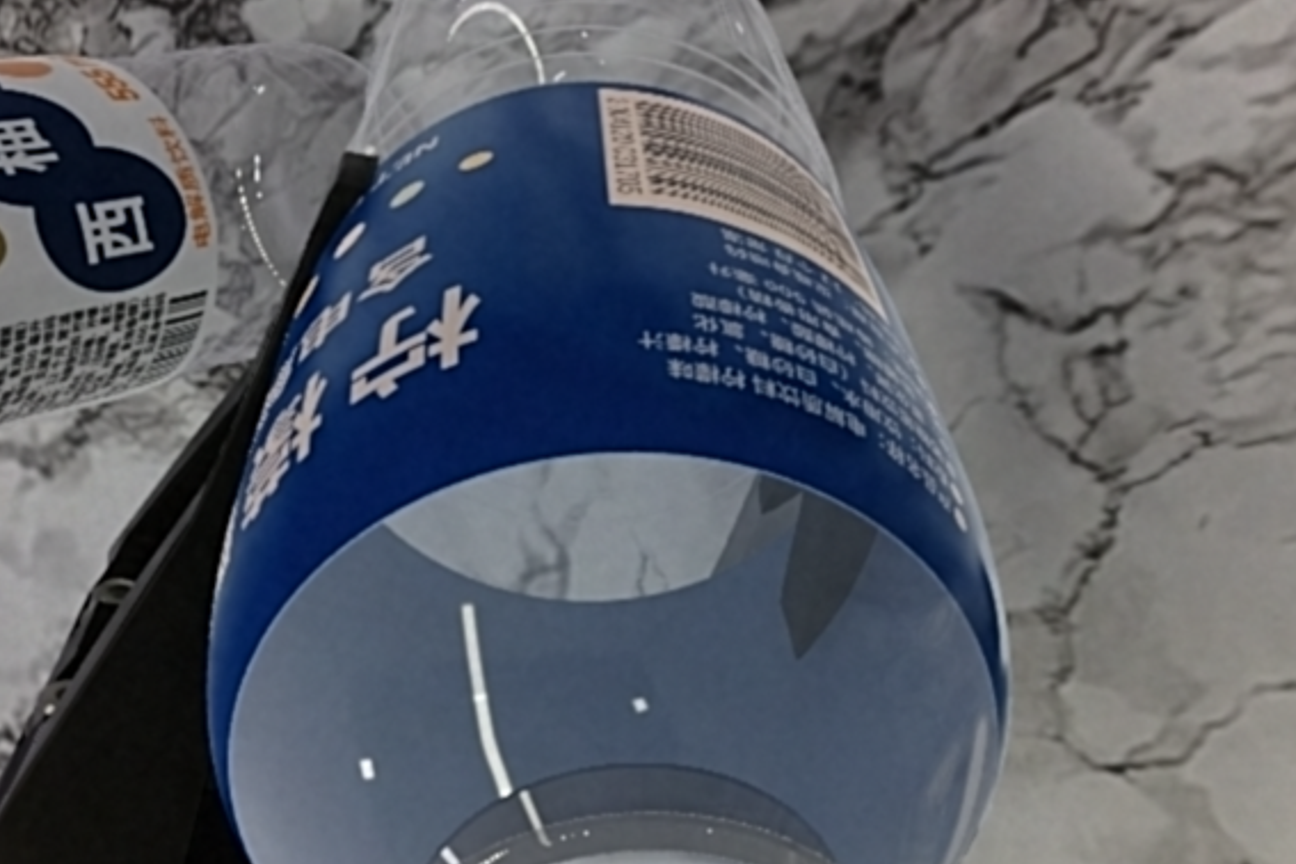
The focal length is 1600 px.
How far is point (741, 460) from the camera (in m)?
0.102
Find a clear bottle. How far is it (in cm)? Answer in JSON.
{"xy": [440, 691], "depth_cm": 9.8}
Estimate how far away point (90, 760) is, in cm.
15.4
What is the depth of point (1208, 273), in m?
0.288
